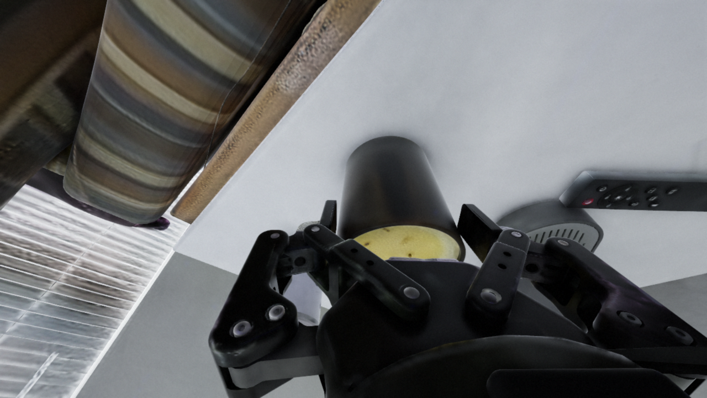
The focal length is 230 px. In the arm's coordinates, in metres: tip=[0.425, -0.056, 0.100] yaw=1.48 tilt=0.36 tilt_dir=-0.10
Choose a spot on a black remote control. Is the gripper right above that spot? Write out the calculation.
Black remote control: pixel (668, 194)
Spot straight below the gripper: (387, 156)
Error right in the picture ≈ 0.275 m
Error up in the picture ≈ -0.023 m
Picture right, in the arm's axes = (cos(yaw), sin(yaw)) = (cos(1.48), sin(1.48)) = (0.091, 0.996)
Picture up, in the arm's axes = (-sin(yaw), cos(yaw)) = (-0.996, 0.091)
Move = error right × picture right + error up × picture up = 0.275 × (0.091, 0.996) + (-0.023) × (-0.996, 0.091) = (0.048, 0.272) m
Goal = tip + move = (0.425, -0.056) + (0.048, 0.272) = (0.473, 0.216) m
Length of the move = √(0.048² + 0.272²) = 0.276 m
Lined up (within 0.02 m)? 0.276 ≥ 0.02, so no
